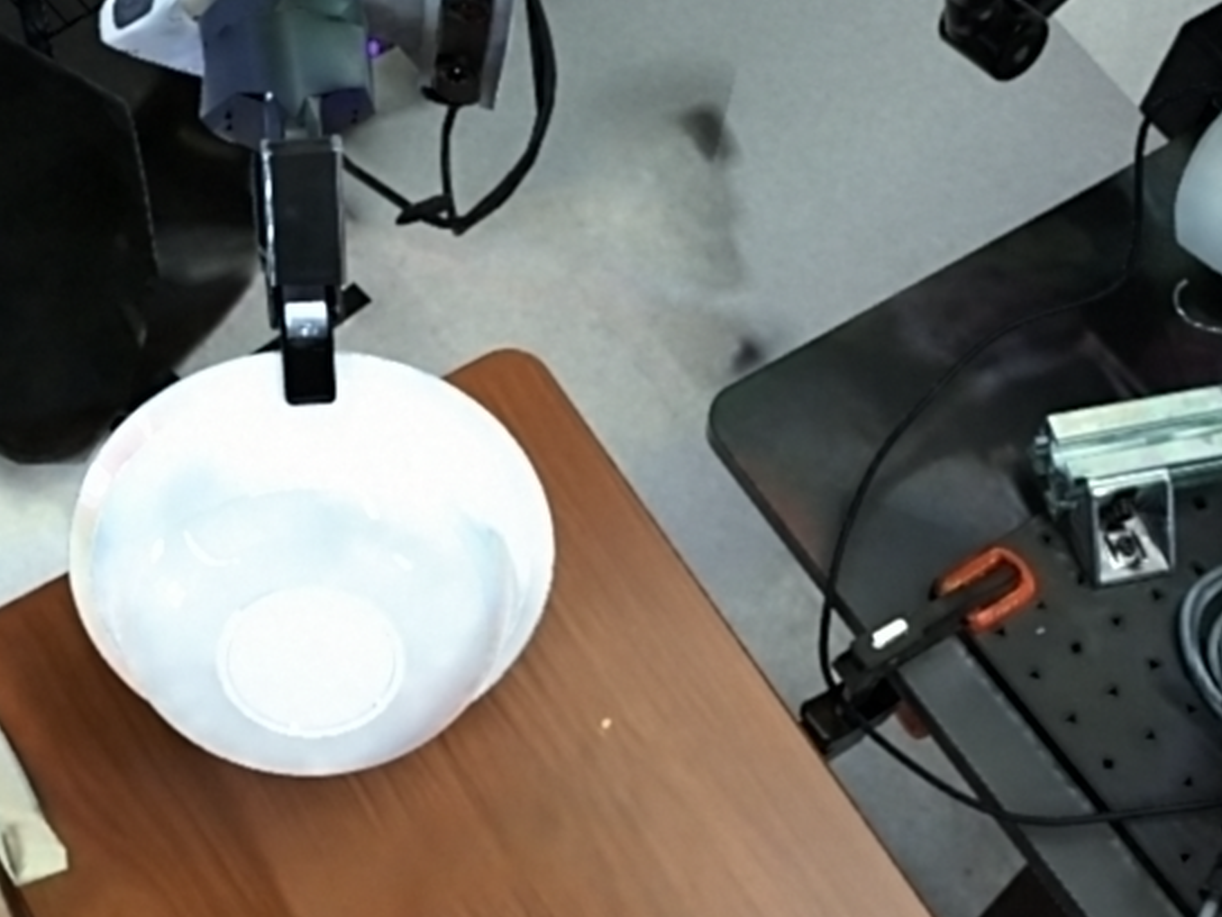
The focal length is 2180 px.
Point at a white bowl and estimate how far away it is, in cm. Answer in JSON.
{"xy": [405, 502], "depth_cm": 85.9}
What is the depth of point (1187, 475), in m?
1.04
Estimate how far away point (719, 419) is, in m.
1.11
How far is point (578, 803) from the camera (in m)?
0.97
